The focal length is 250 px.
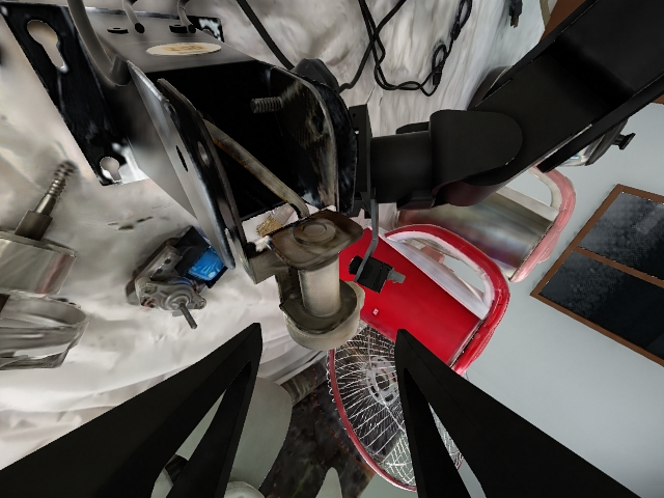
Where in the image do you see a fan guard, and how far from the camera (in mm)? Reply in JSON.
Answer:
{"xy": [337, 398], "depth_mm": 443}

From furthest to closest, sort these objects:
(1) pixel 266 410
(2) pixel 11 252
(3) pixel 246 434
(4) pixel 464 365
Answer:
1. (1) pixel 266 410
2. (3) pixel 246 434
3. (4) pixel 464 365
4. (2) pixel 11 252

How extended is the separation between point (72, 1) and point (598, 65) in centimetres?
27.7

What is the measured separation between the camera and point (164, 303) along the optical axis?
21.6 cm

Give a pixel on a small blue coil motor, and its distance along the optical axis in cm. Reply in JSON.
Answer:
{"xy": [170, 274], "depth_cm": 22.4}

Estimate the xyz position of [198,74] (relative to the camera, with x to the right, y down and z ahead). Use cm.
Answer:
(-5.0, -6.6, 9.5)

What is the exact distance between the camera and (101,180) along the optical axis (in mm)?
173

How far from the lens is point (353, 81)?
0.835 feet

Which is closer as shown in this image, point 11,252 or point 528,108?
point 11,252

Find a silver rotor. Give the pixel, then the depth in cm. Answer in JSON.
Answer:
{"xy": [26, 287], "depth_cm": 13.6}

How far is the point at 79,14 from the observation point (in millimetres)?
96

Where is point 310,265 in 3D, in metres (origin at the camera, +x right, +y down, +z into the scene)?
(-0.007, 0.005, 0.078)

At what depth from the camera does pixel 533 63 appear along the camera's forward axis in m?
0.17

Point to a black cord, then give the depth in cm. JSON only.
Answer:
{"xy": [458, 27], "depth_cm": 35.3}

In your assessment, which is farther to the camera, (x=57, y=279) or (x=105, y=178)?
(x=105, y=178)

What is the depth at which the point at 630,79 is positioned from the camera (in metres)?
0.15

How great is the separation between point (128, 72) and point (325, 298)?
10.4 centimetres

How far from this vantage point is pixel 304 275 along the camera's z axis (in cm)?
9.4

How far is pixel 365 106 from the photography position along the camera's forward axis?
0.18 meters

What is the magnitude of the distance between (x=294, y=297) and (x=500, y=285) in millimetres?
323

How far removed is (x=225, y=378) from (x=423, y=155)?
0.19m
